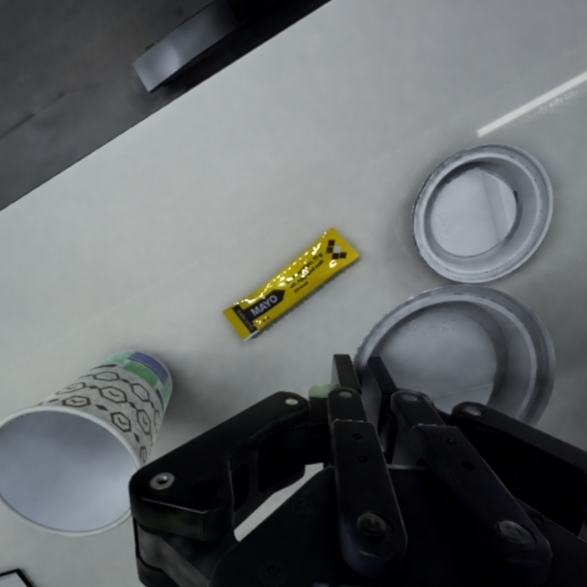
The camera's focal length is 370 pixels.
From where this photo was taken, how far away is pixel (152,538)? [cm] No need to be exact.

approx. 8 cm

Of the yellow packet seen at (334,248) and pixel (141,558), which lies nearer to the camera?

pixel (141,558)

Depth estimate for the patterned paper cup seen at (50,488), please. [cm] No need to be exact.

approx. 23 cm

